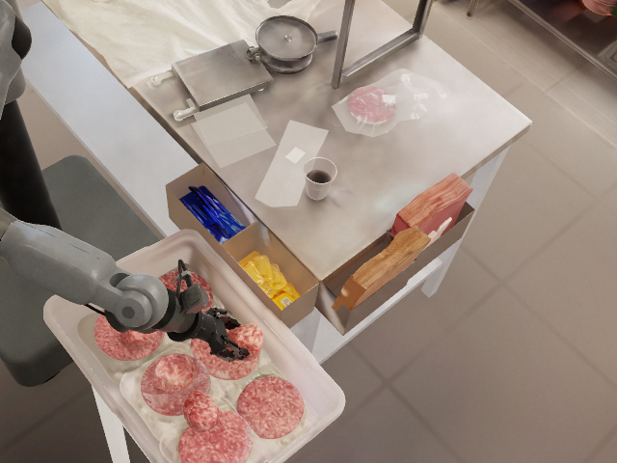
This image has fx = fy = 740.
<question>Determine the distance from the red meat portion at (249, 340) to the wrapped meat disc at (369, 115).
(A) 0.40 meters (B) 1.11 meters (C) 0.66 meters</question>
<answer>(C) 0.66 meters</answer>
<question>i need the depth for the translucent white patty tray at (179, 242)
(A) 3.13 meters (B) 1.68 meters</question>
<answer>(B) 1.68 meters</answer>
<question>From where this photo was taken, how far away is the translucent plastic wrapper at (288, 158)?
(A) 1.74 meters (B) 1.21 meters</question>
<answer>(A) 1.74 meters</answer>
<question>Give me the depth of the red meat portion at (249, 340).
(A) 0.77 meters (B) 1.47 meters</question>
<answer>(B) 1.47 meters</answer>
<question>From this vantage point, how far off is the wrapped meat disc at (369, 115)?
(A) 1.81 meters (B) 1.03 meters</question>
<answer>(A) 1.81 meters</answer>
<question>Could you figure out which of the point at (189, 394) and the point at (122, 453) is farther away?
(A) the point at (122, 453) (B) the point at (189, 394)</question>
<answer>(A) the point at (122, 453)</answer>
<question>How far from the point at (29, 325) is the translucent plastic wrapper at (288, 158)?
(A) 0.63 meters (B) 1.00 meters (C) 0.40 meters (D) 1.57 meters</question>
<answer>(B) 1.00 meters</answer>
